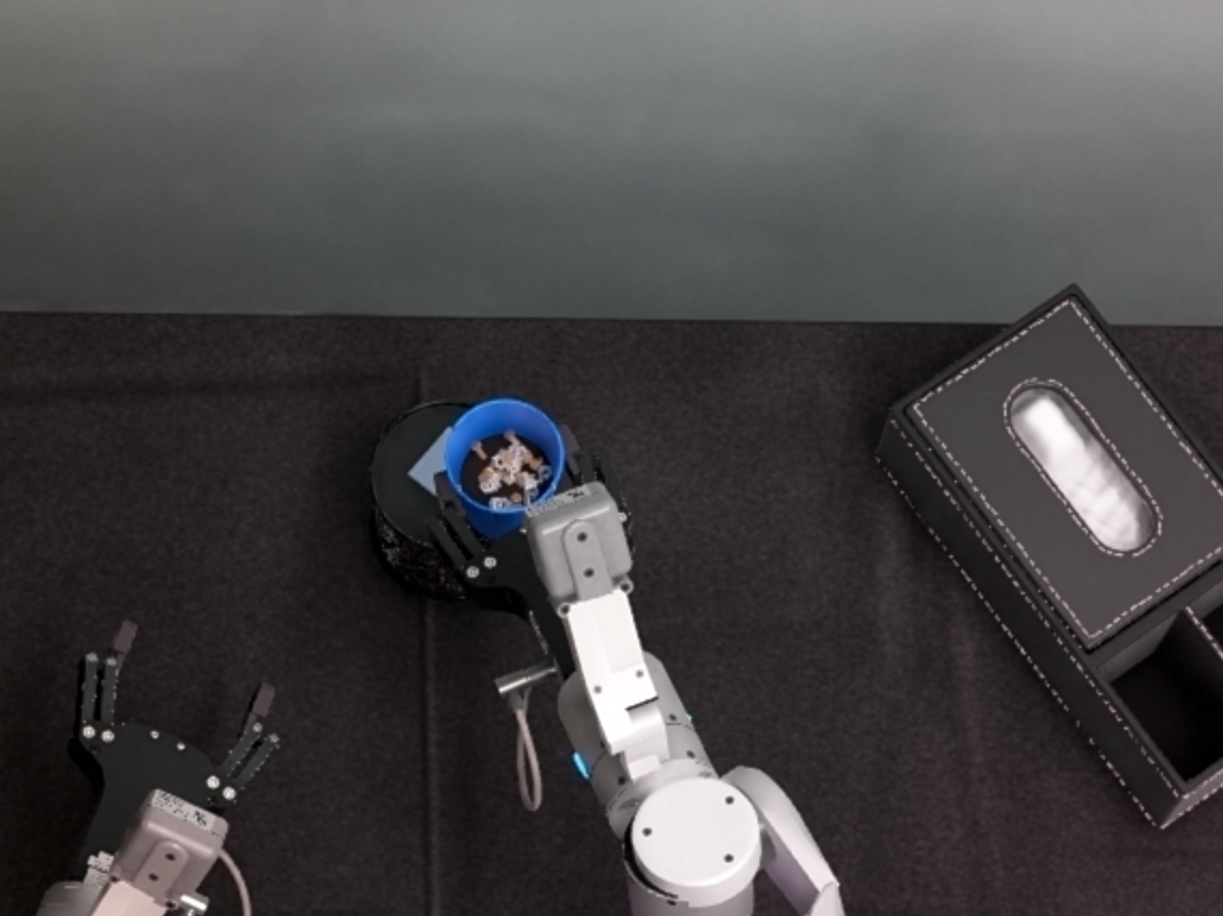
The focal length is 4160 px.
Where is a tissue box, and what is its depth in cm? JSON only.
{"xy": [1061, 355], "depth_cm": 226.5}
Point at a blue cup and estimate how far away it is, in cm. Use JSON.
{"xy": [520, 415], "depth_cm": 214.9}
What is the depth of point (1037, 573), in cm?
222.8
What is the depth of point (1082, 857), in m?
2.280
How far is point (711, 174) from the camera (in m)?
2.862
